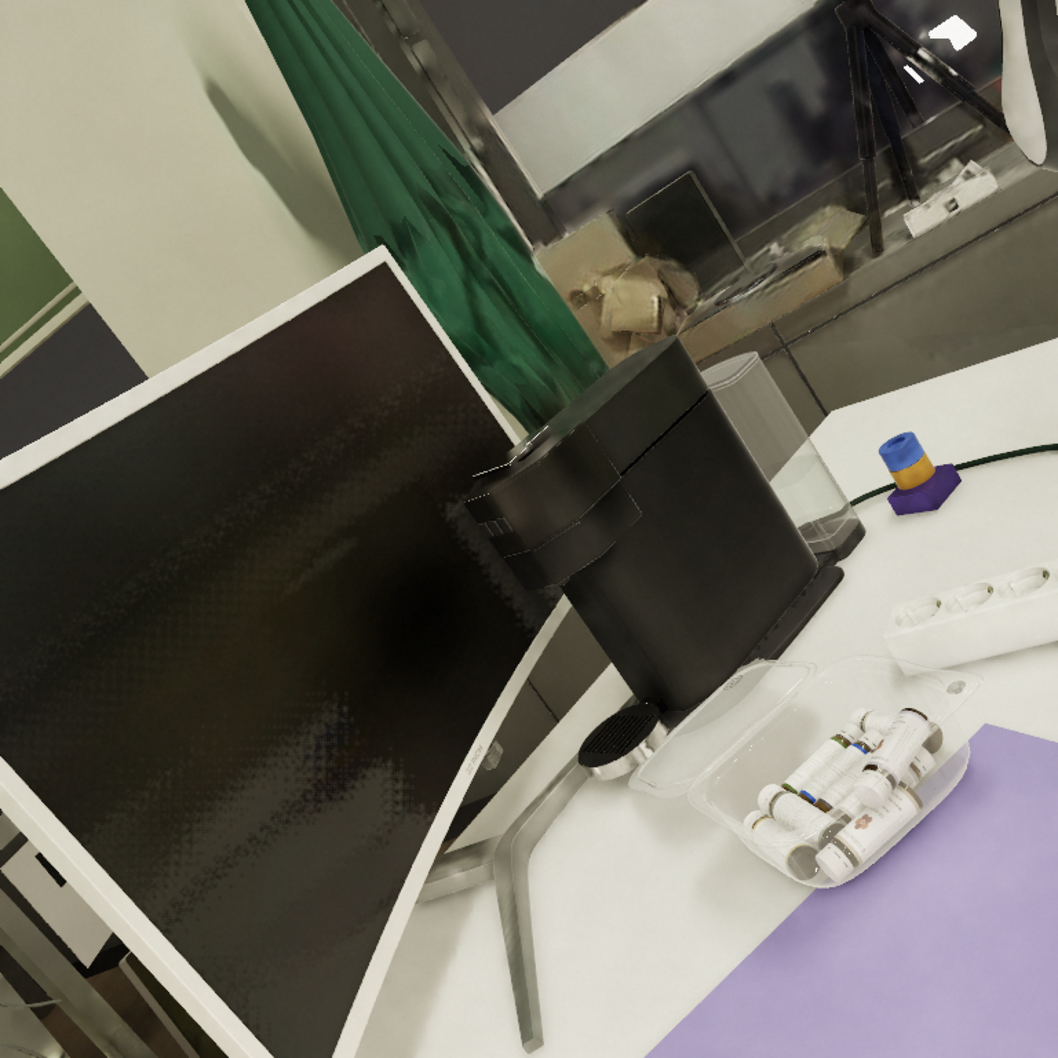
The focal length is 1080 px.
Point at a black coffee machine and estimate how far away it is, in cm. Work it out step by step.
Location: (649, 579)
Endpoints: (558, 413), (784, 651)
Size in the image = sqrt((784 - 558)**2 + (651 - 413)**2) = 328 px
Physical size ~ 31.2 cm
Distance = focal length * physical size / size in the image = 1080 * 31.2 / 328 = 102.7 cm
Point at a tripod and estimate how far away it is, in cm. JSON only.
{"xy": [857, 26], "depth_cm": 192.4}
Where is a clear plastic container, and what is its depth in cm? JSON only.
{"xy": [736, 722], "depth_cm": 88.2}
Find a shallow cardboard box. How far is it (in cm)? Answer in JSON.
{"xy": [816, 272], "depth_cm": 199.3}
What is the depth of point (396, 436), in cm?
105.4
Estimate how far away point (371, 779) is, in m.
0.83
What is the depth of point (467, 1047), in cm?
79.3
